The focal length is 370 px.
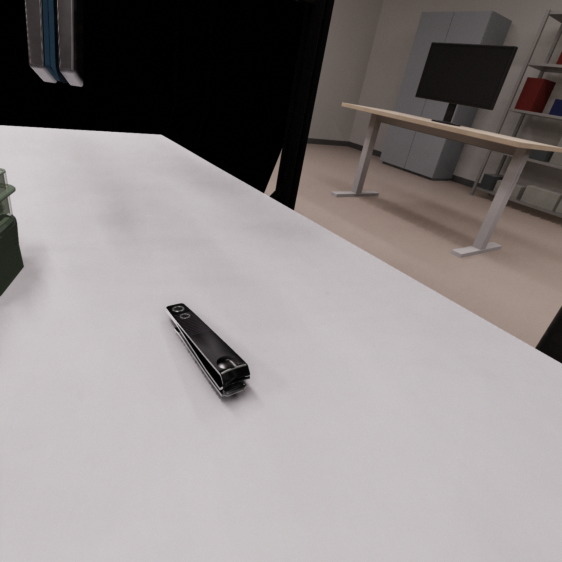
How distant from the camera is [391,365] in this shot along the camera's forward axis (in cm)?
16.2

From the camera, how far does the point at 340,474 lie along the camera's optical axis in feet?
0.369

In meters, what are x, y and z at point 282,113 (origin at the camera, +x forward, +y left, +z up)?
(1.554, -0.008, 0.704)

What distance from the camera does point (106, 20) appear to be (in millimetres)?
1068

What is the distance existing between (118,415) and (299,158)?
146.7 cm

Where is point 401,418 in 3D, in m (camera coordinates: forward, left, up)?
(0.136, -0.044, -0.050)

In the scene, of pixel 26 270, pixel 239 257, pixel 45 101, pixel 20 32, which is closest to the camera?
pixel 26 270

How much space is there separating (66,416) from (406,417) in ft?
0.379

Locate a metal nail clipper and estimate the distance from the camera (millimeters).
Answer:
(216, 360), 129 millimeters

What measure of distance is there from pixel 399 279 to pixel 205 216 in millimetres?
149

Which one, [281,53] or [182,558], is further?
[281,53]

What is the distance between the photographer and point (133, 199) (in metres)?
0.291

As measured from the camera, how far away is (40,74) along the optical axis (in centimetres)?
17.0

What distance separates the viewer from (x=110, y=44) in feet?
3.600

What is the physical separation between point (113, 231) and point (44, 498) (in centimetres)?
17.2

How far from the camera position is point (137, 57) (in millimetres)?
1167

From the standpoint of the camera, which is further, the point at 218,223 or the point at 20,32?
the point at 20,32

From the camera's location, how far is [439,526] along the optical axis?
0.103 m
